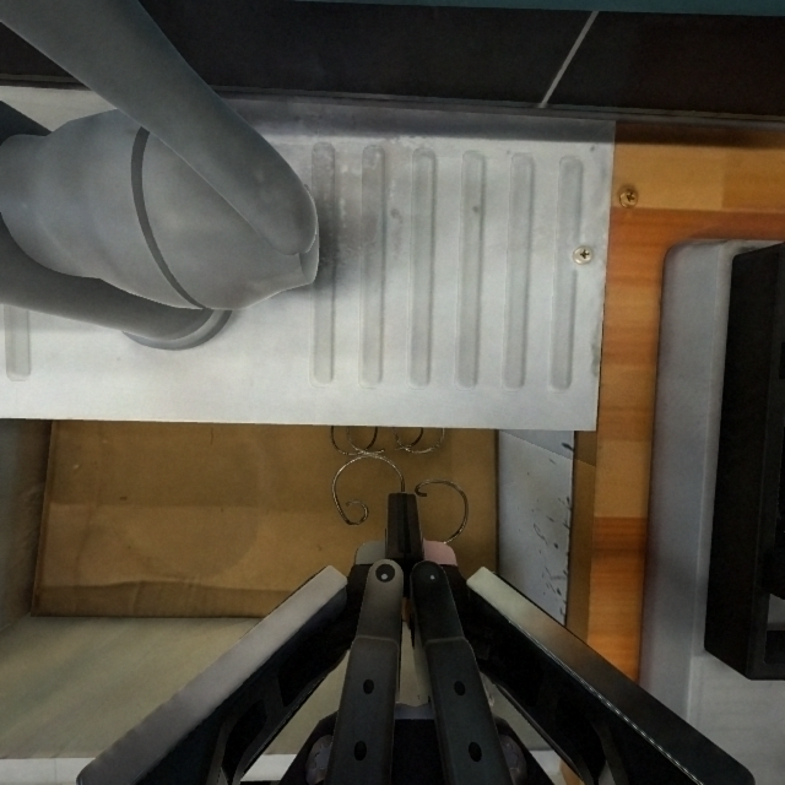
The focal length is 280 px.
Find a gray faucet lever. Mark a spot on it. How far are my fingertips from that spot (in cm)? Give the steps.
Where the fingertips would meet: at (401, 512), depth ≈ 13.8 cm
Gray faucet lever: at (160, 174), depth ≈ 4.1 cm
Forward = object depth - fingertip depth = 4.1 - 13.8 = -9.7 cm
Right of the fingertips ≈ -3.9 cm
Down from the fingertips ≈ -9.1 cm
Total distance = √(forward² + right² + down²) = √((-9.7)² + (-3.9)² + (-9.1)²) = 13.9 cm
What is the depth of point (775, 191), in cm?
10.6
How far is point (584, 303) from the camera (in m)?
0.106
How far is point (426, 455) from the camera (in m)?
0.197
